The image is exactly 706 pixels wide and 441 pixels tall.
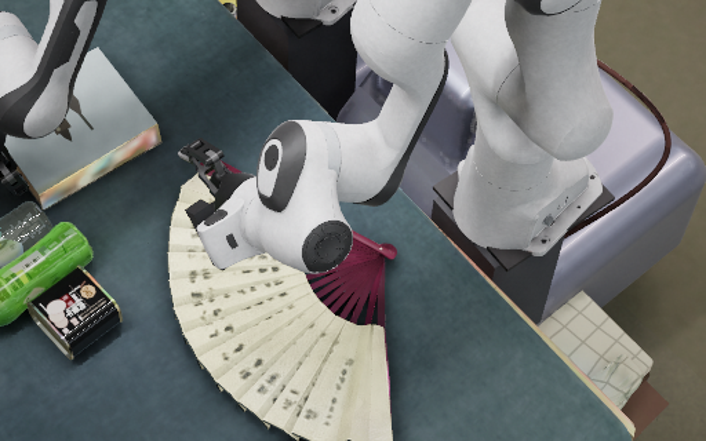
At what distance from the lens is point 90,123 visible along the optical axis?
247.5 cm

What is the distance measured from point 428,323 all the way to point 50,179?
57.1 cm

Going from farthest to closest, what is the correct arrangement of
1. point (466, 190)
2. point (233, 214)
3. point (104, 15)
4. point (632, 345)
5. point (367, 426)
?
1. point (632, 345)
2. point (104, 15)
3. point (466, 190)
4. point (367, 426)
5. point (233, 214)

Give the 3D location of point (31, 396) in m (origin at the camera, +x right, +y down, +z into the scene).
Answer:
(-0.433, 0.236, 2.305)

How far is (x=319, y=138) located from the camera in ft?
6.696

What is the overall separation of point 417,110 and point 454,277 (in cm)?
45.0

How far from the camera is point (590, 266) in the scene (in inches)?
112.50

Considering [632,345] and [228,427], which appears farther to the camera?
[632,345]

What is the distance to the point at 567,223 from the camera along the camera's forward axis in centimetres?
245.6

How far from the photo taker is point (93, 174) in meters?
2.460

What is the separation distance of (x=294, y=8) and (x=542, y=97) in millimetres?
632

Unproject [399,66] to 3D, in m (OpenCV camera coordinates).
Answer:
(0.052, -0.172, 1.913)

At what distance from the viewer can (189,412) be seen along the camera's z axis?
2300mm

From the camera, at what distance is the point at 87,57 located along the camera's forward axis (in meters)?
2.532

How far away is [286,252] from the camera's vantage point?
2045 millimetres

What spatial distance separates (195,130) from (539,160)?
0.546 metres

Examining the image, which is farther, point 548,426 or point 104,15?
point 104,15

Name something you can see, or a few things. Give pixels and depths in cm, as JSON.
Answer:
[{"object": "black tin", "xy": [71, 316], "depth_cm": 230.5}]
